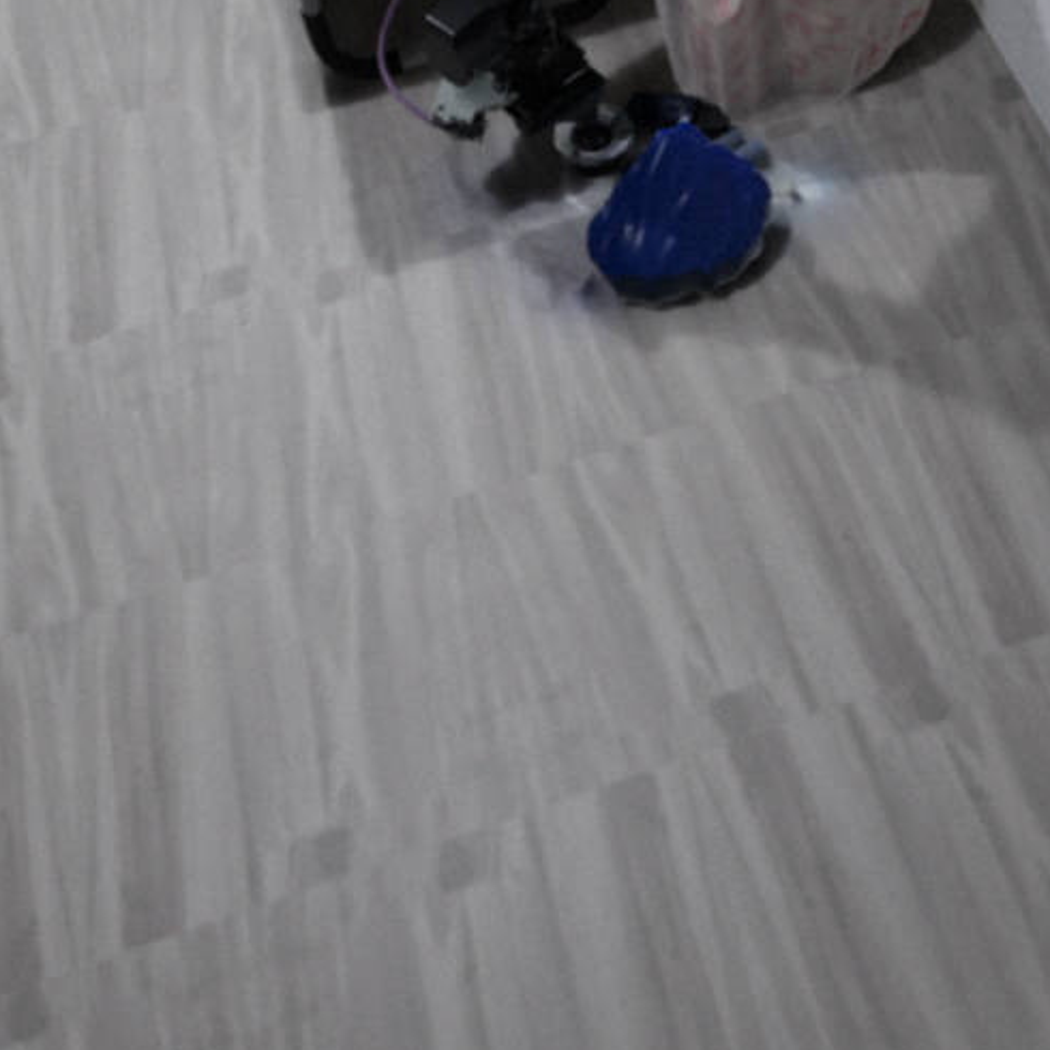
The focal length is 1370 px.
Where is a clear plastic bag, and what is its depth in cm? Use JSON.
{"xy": [800, 5], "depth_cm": 133.6}
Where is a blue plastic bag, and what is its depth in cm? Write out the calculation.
Location: (667, 238)
Endpoints: (631, 299), (733, 152)
Size in the image = √((733 - 631)² + (299 - 152)²) = 179 px
Actual size ≈ 17.9 cm
Depth = focal length × actual size / size in the image = 1370 × 17.9 / 179 = 137.0 cm
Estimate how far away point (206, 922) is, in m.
1.103
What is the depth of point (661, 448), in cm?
130.4
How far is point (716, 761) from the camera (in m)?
1.146
